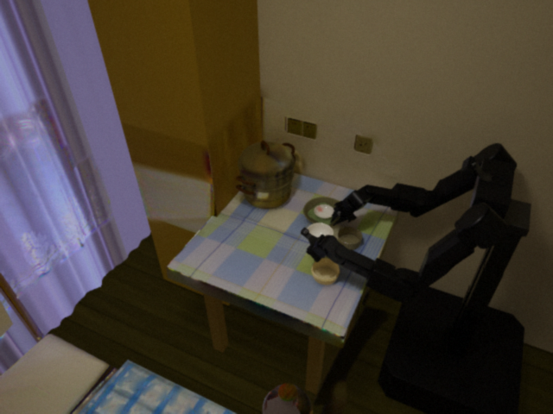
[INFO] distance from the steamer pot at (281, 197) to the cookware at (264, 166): 0.20 meters
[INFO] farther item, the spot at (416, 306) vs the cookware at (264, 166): the spot at (416, 306)
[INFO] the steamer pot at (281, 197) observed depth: 2.21 meters
